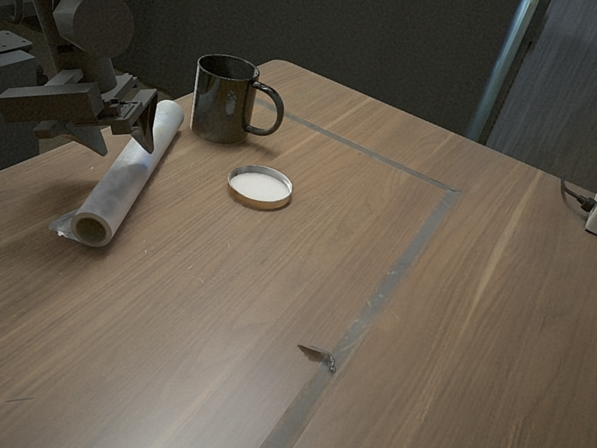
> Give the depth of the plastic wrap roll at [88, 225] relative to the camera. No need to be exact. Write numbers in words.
sixty-seven centimetres
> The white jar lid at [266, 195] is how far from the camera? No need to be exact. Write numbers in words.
eighty-one centimetres
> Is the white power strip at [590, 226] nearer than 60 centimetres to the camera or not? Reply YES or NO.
NO
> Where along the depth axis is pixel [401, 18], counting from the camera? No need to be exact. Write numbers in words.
two hundred nineteen centimetres
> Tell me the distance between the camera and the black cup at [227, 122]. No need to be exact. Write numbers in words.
eighty-eight centimetres
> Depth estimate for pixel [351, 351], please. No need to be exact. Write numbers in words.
sixty-two centimetres
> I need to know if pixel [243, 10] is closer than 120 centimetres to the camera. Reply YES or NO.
NO
